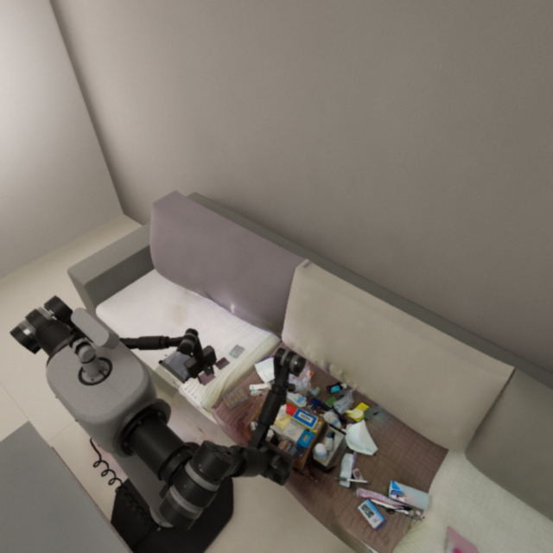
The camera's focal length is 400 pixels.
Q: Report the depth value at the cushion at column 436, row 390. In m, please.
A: approx. 1.53 m
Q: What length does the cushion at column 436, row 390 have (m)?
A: approx. 0.90 m
